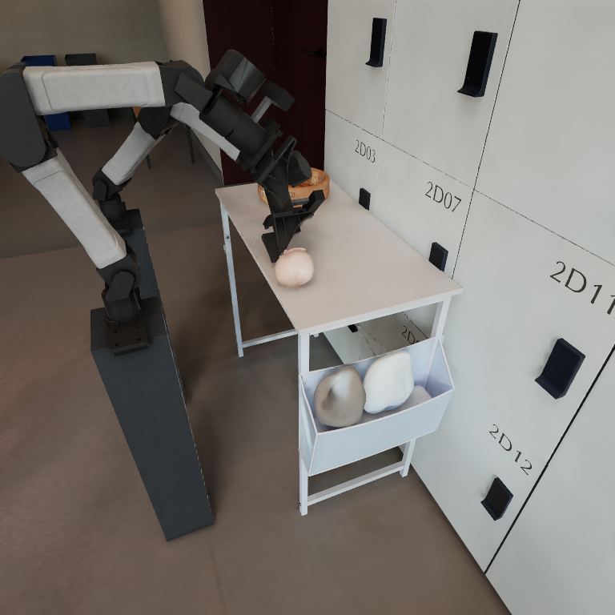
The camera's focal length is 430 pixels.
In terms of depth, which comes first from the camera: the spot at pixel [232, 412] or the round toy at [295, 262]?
the round toy at [295, 262]
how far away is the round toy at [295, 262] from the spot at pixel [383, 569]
0.909 m
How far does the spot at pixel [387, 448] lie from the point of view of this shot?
1.128 m
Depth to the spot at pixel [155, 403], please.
0.953 m
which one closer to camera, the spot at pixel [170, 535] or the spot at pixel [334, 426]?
the spot at pixel [334, 426]
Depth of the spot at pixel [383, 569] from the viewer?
1.216 m
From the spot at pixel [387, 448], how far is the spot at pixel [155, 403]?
0.591 m
